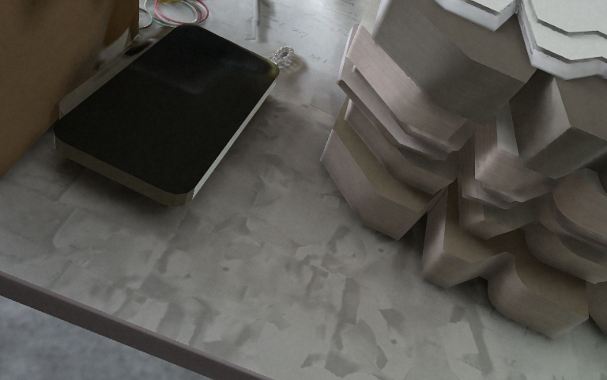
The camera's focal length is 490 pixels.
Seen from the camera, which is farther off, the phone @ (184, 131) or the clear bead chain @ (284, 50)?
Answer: the clear bead chain
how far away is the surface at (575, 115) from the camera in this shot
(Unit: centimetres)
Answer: approx. 21.6 cm
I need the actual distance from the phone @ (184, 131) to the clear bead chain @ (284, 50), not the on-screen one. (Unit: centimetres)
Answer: approx. 17.6 cm
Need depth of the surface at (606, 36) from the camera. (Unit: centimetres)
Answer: approx. 27.9 cm
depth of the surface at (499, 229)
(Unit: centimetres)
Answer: approx. 28.2 cm
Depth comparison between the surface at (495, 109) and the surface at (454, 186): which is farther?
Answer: the surface at (454, 186)
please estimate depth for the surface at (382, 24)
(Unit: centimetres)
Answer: approx. 26.6 cm
